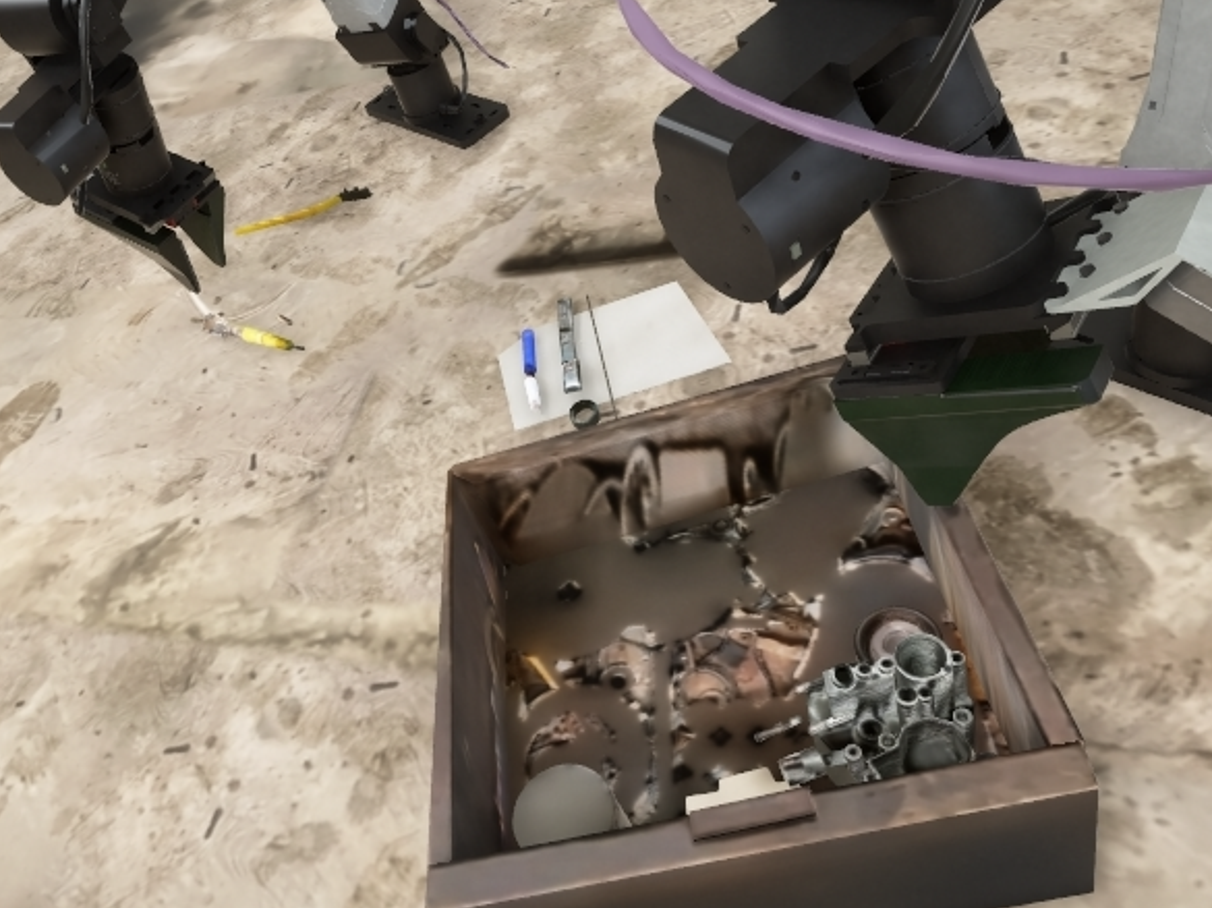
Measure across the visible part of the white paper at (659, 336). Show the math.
True span ≈ 8.2 cm
Endpoints: (603, 355), (704, 321)
Span in the image = √((704 - 603)² + (355 - 321)²) = 107 px
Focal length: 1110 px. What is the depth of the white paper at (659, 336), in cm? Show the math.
Distance = focal length × true span / span in the image = 1110 × 8.2 / 107 = 85.1 cm
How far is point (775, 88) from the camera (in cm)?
35.6
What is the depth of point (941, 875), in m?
0.484
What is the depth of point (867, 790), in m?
0.465
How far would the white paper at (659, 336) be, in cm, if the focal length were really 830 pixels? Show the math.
Distance = focal length × true span / span in the image = 830 × 8.2 / 107 = 63.6 cm
